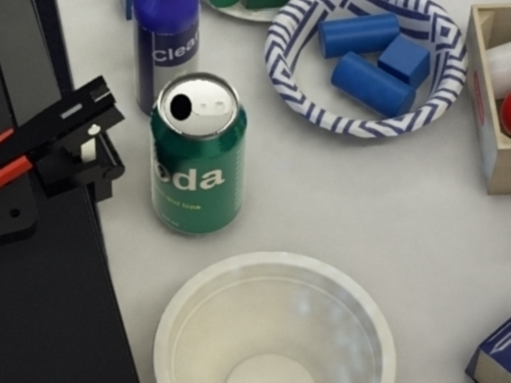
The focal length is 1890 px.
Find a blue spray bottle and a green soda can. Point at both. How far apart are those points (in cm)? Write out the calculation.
Blue spray bottle: at (166, 2), depth ≈ 131.4 cm
Green soda can: at (207, 145), depth ≈ 125.9 cm
Offset across the image ≈ 9.9 cm
Depth offset = 131.4 - 125.9 = 5.5 cm
Straight-line distance = √(offset across the image² + depth offset²) = √(9.9² + 5.5²) = 11.3 cm
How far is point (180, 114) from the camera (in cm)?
127.0
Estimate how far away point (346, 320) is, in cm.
126.0
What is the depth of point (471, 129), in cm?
140.2
